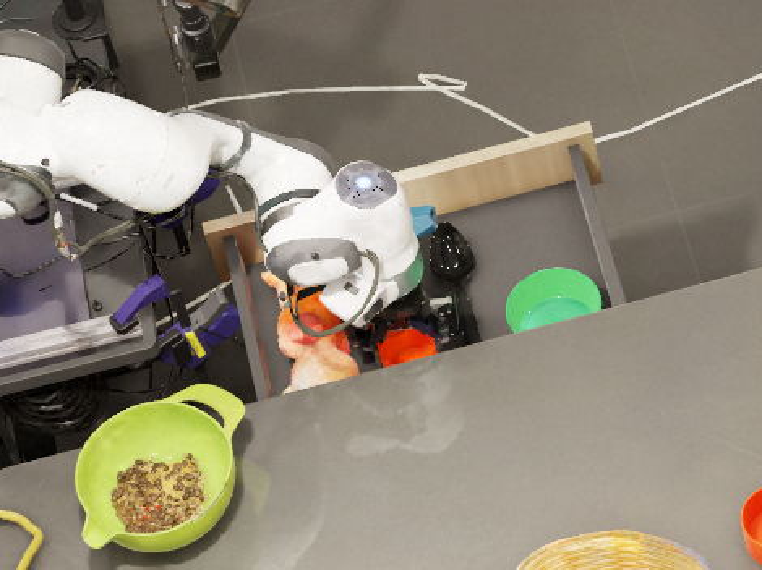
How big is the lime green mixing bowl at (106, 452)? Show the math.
Actual size ≈ 19.4 cm
Edges: (78, 461), (235, 471)
Size in pixels = sqrt((235 - 78)^2 + (471 - 461)^2) = 157 px
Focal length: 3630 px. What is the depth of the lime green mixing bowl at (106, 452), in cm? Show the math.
Distance from the camera = focal length * actual size / size in pixels = 3630 * 19.4 / 157 = 448.5 cm
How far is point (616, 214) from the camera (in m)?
5.61
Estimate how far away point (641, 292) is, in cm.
551.9
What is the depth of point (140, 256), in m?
4.64
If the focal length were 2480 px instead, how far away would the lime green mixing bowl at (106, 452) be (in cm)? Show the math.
Distance from the camera = focal length * actual size / size in pixels = 2480 * 19.4 / 157 = 306.4 cm
